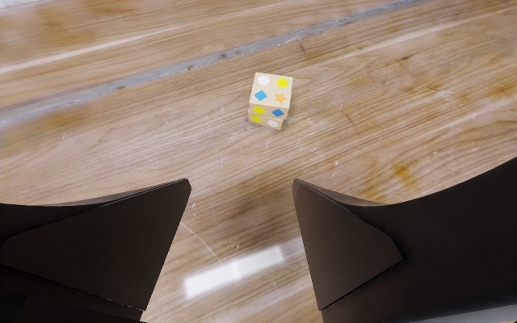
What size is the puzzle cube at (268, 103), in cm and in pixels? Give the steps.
Real size: about 6.7 cm
Edges: (265, 126), (274, 75)
Size in the image = sqrt((274 - 265)^2 + (126 - 75)^2) = 52 px
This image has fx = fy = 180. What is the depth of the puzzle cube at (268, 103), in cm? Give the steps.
Distance = focal length * real size / size in the image = 180 * 6.7 / 52 = 23.2 cm
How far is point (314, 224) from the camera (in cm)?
8.5
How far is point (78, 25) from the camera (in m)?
0.338
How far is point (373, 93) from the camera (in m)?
0.294
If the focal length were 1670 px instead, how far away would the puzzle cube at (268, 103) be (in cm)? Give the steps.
Distance = focal length * real size / size in the image = 1670 * 6.7 / 52 = 215.2 cm
